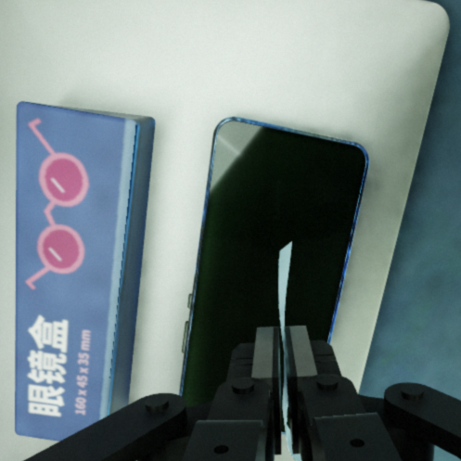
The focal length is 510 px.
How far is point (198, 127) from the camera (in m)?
0.24
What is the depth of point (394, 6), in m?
0.23
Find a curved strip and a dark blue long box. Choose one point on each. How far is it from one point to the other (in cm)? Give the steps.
Curved strip: at (286, 259), depth ~ 14.6 cm
Dark blue long box: at (92, 178), depth ~ 21.2 cm
Difference in the image plane ~ 9.2 cm
Depth difference = 21.2 - 14.6 = 6.6 cm
Straight-line distance = sqrt(difference in the image plane**2 + depth difference**2) = sqrt(9.2**2 + 6.6**2) = 11.3 cm
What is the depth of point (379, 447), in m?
0.09
